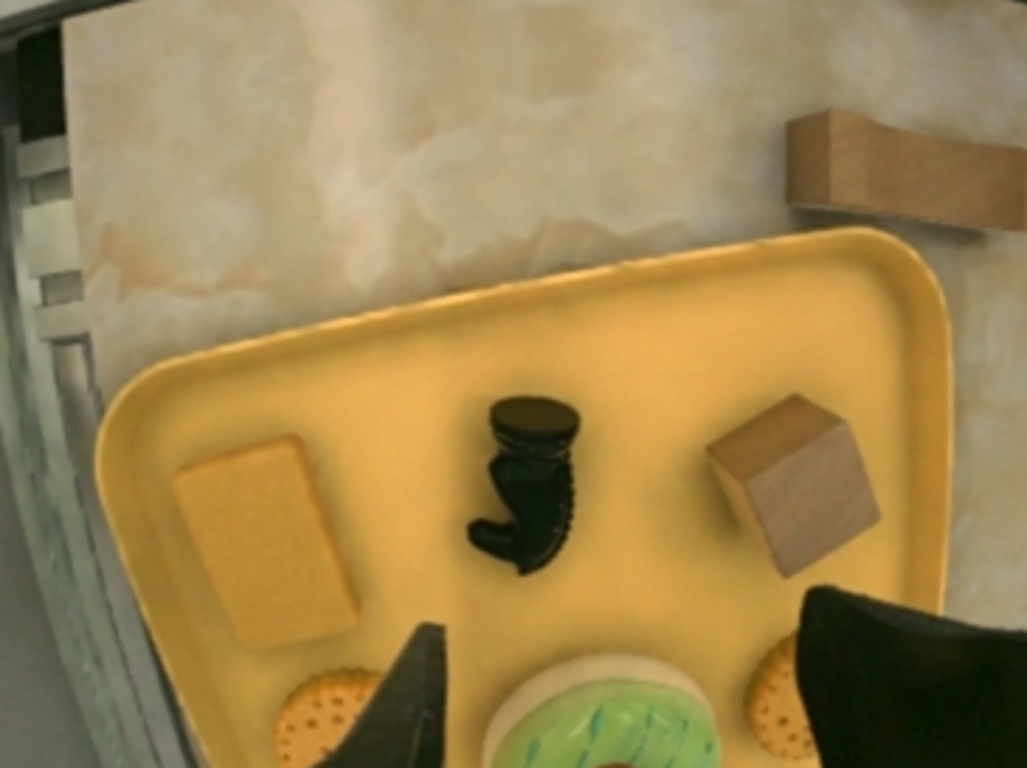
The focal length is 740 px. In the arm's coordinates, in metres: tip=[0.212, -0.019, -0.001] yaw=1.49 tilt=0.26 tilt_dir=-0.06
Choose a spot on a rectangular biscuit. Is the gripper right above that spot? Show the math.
Rectangular biscuit: pixel (296, 564)
Where the gripper would land: (535, 461)
Gap right in the picture ~ -0.058 m
Gap up in the picture ~ -0.027 m
Picture right, in the arm's axes = (cos(yaw), sin(yaw)) = (cos(1.49), sin(1.49)) = (0.081, 0.997)
Picture up, in the arm's axes = (-sin(yaw), cos(yaw)) = (-0.997, 0.081)
Move = gap right * picture right + gap up * picture up = -0.058 * (0.081, 0.997) + (-0.027) * (-0.997, 0.081) = (0.022, -0.060) m
Goal = tip + move = (0.212, -0.019) + (0.022, -0.060) = (0.234, -0.079) m
Distance to move = sqrt(0.022**2 + (-0.060)**2) = 0.064 m
Lined up (within 0.02 m)? 0.064 >= 0.02, so no
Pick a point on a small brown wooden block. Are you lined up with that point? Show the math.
Small brown wooden block: pixel (806, 499)
Where the gripper would land: (535, 461)
Gap right in the picture ~ 0.062 m
Gap up in the picture ~ -0.004 m
Picture right, in the arm's axes = (cos(yaw), sin(yaw)) = (cos(1.49), sin(1.49)) = (0.081, 0.997)
Picture up, in the arm's axes = (-sin(yaw), cos(yaw)) = (-0.997, 0.081)
Move = gap right * picture right + gap up * picture up = 0.062 * (0.081, 0.997) + (-0.004) * (-0.997, 0.081) = (0.009, 0.061) m
Goal = tip + move = (0.212, -0.019) + (0.009, 0.061) = (0.221, 0.042) m
Distance to move = sqrt(0.009**2 + 0.061**2) = 0.062 m
Lined up (within 0.02 m)? 0.062 >= 0.02, so no
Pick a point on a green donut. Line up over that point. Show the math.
Green donut: pixel (561, 766)
Where the gripper would land: (535, 461)
Gap right in the picture ~ 0.009 m
Gap up in the picture ~ -0.079 m
Picture right, in the arm's axes = (cos(yaw), sin(yaw)) = (cos(1.49), sin(1.49)) = (0.081, 0.997)
Picture up, in the arm's axes = (-sin(yaw), cos(yaw)) = (-0.997, 0.081)
Move = gap right * picture right + gap up * picture up = 0.009 * (0.081, 0.997) + (-0.079) * (-0.997, 0.081) = (0.079, 0.003) m
Goal = tip + move = (0.212, -0.019) + (0.079, 0.003) = (0.291, -0.016) m
Distance to move = sqrt(0.079**2 + 0.003**2) = 0.079 m
Lined up already (within 0.02 m)? 0.079 >= 0.02, so no
